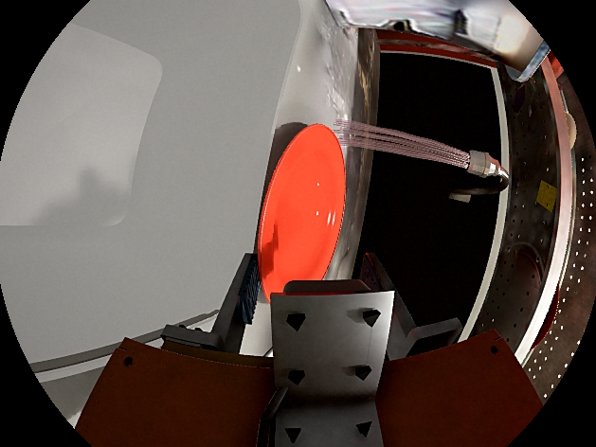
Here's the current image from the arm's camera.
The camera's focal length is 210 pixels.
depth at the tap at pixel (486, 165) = 19.3 centimetres
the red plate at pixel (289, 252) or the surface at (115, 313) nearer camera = The surface at (115, 313)
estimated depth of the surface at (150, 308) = 11.3 centimetres
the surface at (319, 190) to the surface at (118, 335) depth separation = 16.5 centimetres
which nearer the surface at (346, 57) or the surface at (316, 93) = The surface at (316, 93)
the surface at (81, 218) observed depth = 16.7 centimetres
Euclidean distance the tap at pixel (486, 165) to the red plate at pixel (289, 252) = 28.0 centimetres
